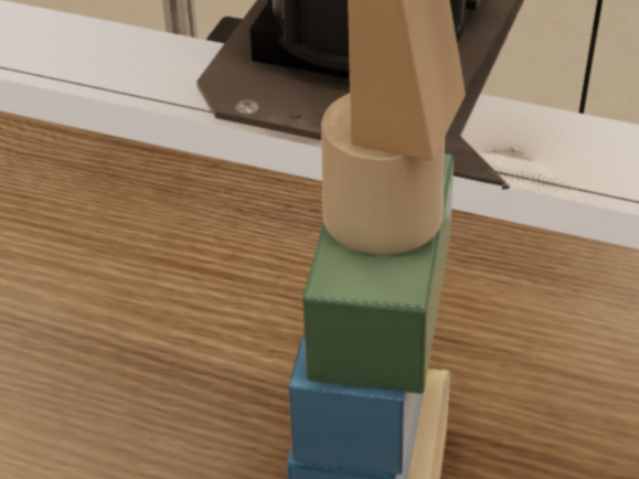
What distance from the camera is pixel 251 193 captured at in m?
0.539

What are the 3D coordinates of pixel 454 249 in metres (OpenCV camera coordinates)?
(0.051, 0.004, 0.511)

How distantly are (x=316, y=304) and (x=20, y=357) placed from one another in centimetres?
18.5

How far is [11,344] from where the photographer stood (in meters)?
0.480

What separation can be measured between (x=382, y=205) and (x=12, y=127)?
0.964 ft

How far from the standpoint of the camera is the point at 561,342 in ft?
1.554

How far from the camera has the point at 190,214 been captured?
20.87 inches

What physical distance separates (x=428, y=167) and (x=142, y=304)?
200 mm

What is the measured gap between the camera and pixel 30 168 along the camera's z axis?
554 millimetres

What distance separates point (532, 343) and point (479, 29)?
0.691 ft

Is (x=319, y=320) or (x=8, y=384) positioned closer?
(x=319, y=320)

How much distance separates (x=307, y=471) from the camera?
364mm

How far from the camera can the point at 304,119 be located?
586 mm

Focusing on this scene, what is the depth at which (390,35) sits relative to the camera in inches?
11.52

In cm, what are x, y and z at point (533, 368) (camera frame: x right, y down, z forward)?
(7.4, 4.4, 46.5)

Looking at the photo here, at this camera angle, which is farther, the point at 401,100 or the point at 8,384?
the point at 8,384

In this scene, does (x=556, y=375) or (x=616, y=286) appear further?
(x=616, y=286)
